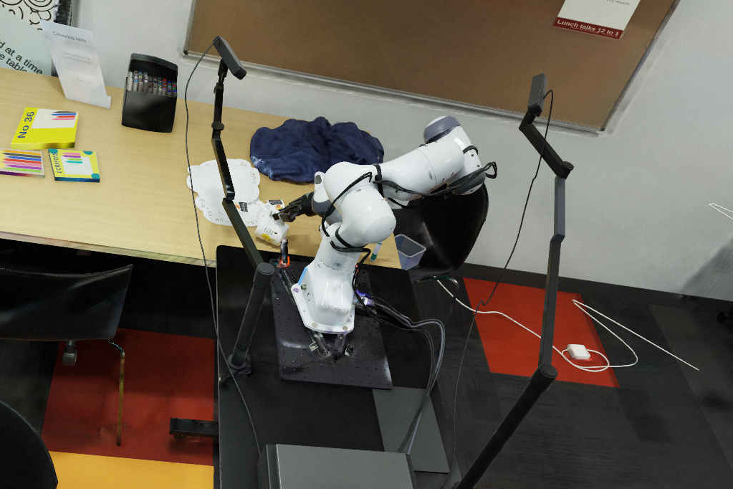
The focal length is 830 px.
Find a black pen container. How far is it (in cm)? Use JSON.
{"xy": [147, 91], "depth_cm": 298.0}
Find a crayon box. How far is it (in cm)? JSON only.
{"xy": [85, 160], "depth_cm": 279.2}
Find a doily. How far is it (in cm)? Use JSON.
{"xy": [244, 176], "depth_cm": 293.2}
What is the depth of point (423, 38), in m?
3.128
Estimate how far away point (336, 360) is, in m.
2.196
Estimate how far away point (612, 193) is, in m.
3.713
